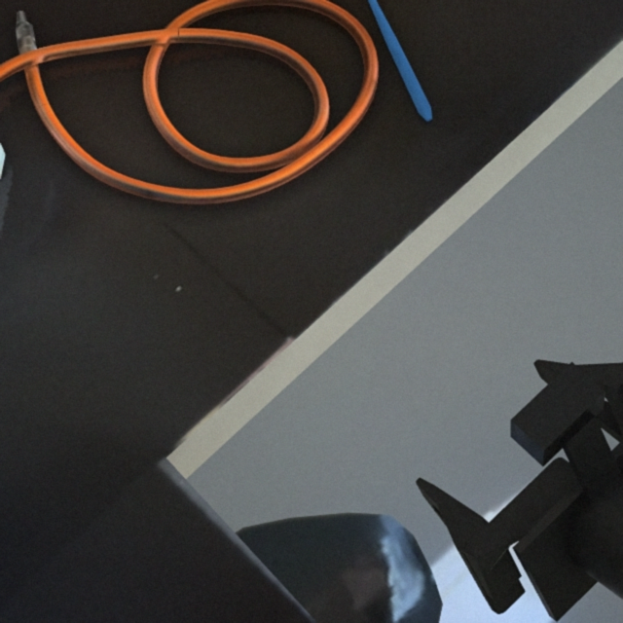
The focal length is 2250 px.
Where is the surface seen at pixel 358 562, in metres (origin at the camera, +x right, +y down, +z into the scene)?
(0.037, 0.198, 1.778)

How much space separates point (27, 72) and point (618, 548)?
51.8 centimetres

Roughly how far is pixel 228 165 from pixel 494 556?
13.73 inches

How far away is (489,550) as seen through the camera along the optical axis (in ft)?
3.693

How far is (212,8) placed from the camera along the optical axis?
1415 mm

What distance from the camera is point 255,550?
1810mm

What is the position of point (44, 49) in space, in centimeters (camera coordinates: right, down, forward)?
(-16.6, -16.3, 140.1)

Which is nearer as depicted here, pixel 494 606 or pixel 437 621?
pixel 494 606

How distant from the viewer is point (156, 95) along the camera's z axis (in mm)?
1392

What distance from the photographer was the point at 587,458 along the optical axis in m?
1.088

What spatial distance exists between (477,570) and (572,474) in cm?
6.8

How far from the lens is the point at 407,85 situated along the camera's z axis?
54.54 inches

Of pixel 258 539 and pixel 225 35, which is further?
pixel 258 539

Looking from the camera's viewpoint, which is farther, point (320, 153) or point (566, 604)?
point (320, 153)

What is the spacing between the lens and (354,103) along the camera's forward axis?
1380 millimetres

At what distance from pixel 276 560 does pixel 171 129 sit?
52.5 cm

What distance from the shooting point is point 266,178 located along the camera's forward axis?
1.361m
